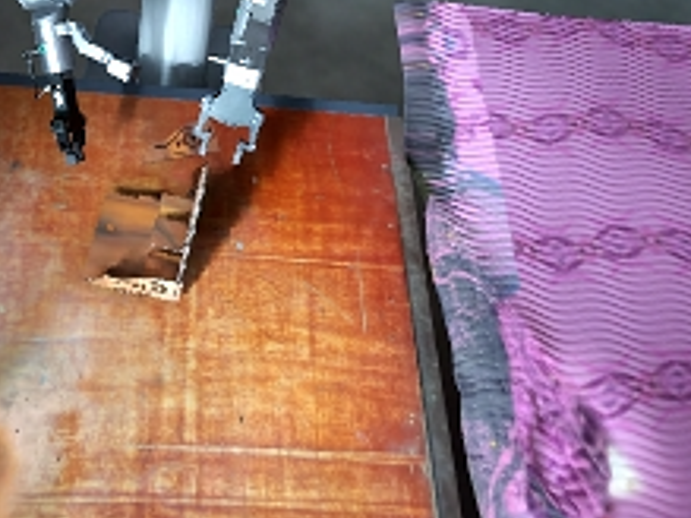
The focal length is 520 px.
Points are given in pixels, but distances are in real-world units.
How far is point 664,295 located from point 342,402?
0.592 metres

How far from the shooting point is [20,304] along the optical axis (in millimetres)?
762

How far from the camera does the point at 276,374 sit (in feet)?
2.921

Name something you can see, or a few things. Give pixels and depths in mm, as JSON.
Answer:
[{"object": "wooden stand", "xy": [121, 270], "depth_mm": 851}]

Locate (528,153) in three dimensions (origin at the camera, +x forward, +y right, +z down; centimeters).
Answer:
(119.4, 29.1, -18.3)

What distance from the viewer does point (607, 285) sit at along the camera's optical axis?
44.09 inches

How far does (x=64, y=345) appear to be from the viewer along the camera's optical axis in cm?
76.4

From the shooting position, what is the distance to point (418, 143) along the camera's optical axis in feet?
3.709

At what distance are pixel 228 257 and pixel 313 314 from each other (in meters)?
0.187

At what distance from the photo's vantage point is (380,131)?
3.985 feet

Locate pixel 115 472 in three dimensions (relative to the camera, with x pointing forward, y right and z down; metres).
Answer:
(0.713, -0.362, 0.338)

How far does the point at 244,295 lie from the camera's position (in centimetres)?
93.3

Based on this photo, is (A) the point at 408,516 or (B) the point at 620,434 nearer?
(A) the point at 408,516

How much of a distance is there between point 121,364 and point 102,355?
37mm

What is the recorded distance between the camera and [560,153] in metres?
1.221

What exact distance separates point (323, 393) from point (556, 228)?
52.8 cm

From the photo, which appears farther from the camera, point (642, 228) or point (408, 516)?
point (642, 228)
